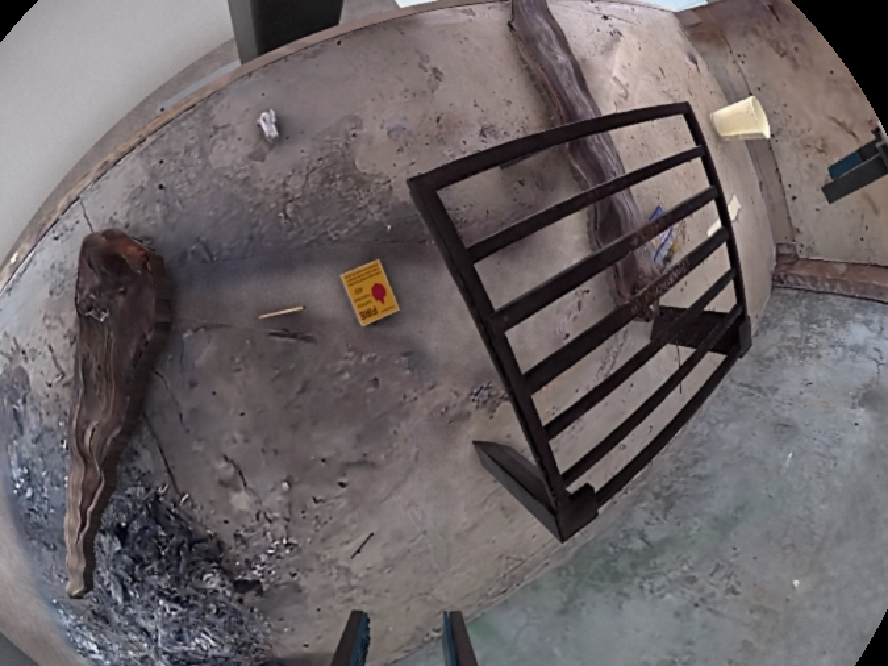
The side offset from the fingertips to the point at (586, 213) works out to 21 centimetres to the right.
The black iron grate at (537, 487) is positioned to the gripper's right.
Along the gripper's pointing direction, the black iron grate at (537, 487) lies ahead of the fingertips by 13 centimetres.
In the wrist view, the vertical jog that puts the tool tip in line with the black iron grate at (537, 487) is 5 centimetres up.
In the pointing direction, the distance still to close between the jaws and the point at (586, 213) is 18 centimetres.
When the point at (220, 288) and the point at (563, 583) are compared by distance to the fingertips, the closer is the point at (220, 288).
